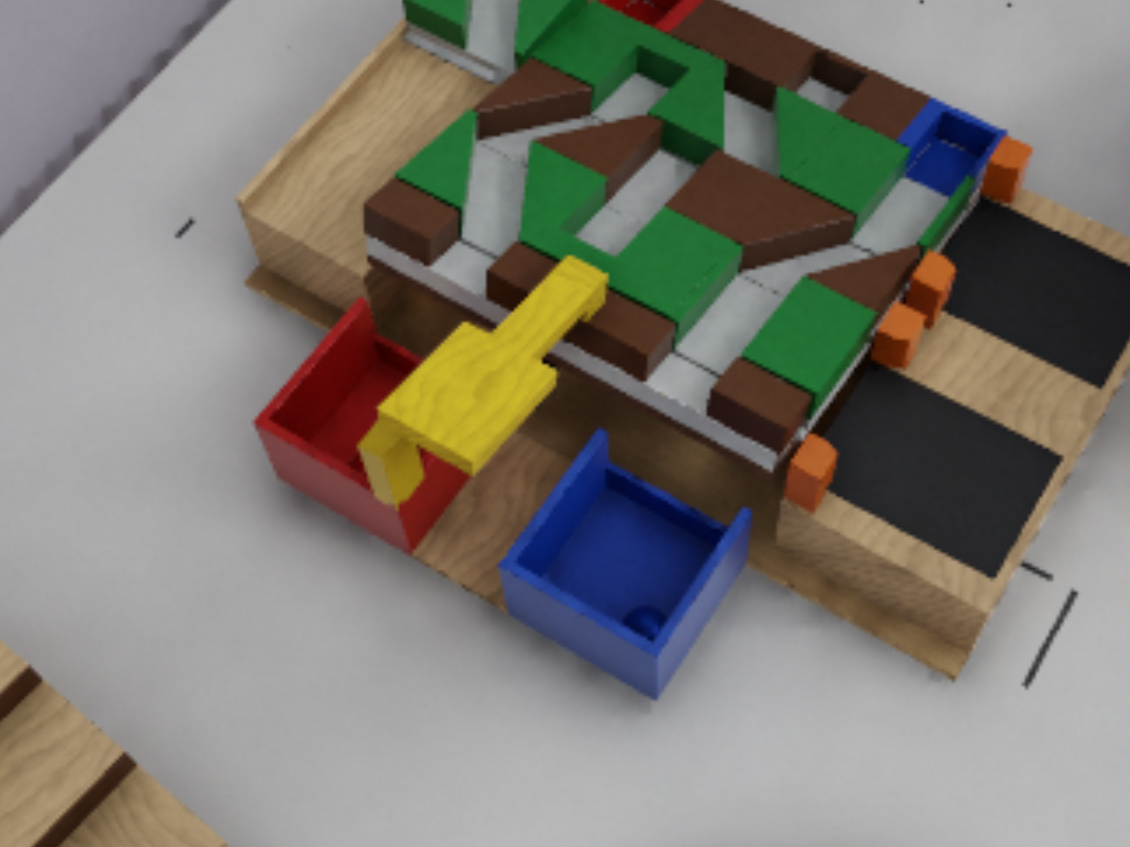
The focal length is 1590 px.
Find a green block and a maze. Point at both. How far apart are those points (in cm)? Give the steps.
Green block: at (806, 348), depth ≈ 54.1 cm
Maze: at (533, 456), depth ≈ 60.0 cm
Gap across the image ≈ 10.5 cm
Depth gap = 60.0 − 54.1 = 5.9 cm
Total distance = √(gap across the image² + depth gap²) = √(10.5² + 5.9²) = 12.0 cm
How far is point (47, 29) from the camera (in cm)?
65.8
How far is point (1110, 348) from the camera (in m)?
0.580
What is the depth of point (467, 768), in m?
0.548
